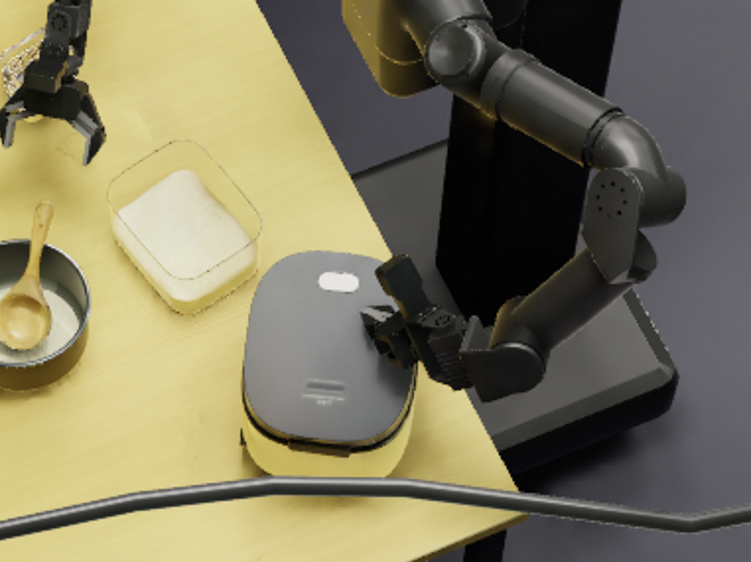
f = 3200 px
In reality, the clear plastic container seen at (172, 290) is 0.2m wide.
